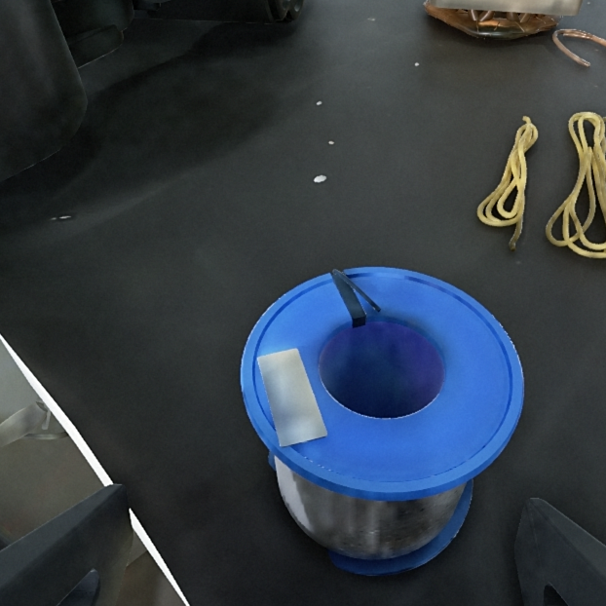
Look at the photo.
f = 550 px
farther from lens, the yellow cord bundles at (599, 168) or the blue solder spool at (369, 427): The yellow cord bundles
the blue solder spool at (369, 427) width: 2.0 inches
